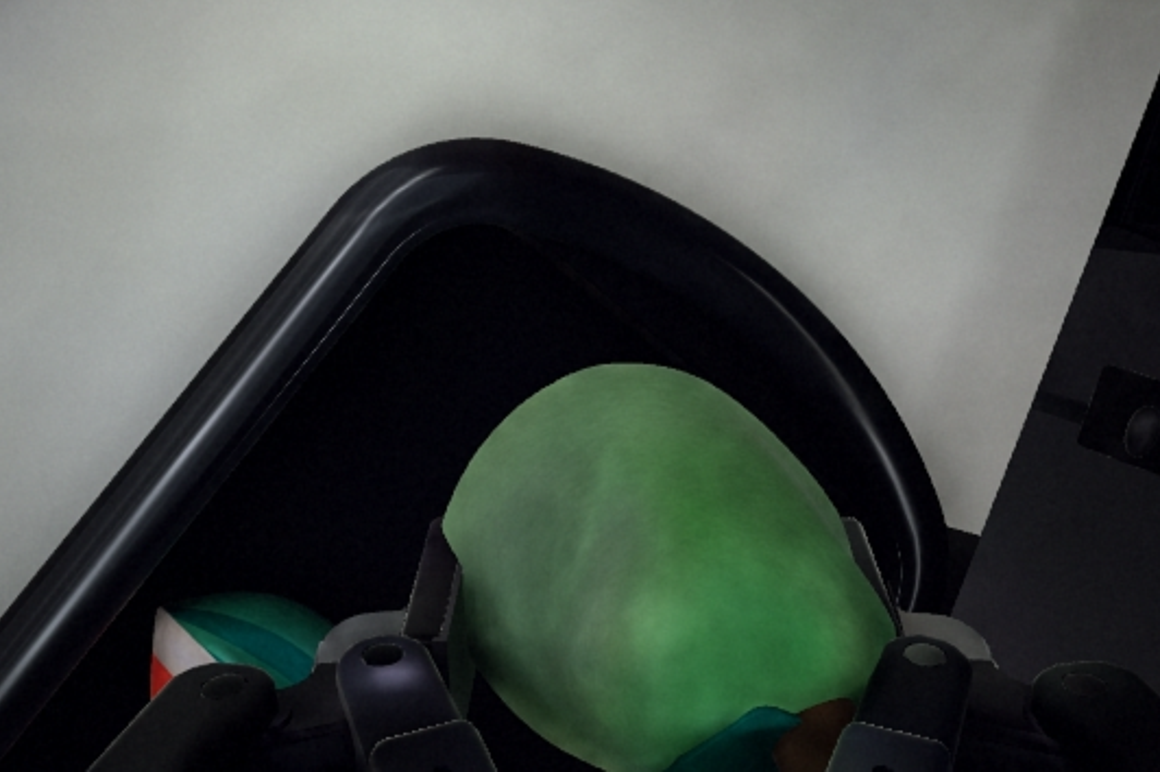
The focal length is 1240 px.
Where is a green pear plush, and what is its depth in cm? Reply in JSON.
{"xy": [725, 631], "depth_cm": 14.8}
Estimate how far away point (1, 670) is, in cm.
21.6
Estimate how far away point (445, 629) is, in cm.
16.6
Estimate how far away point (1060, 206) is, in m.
0.289
